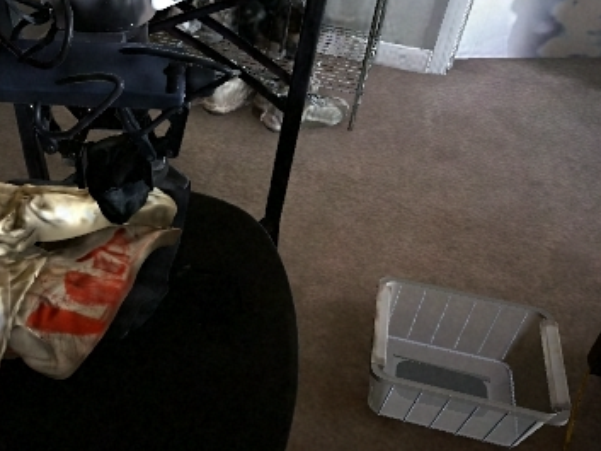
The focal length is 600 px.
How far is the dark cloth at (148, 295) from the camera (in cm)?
69.1
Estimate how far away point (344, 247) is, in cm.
149.0
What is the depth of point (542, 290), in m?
1.405
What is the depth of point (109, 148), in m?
0.585
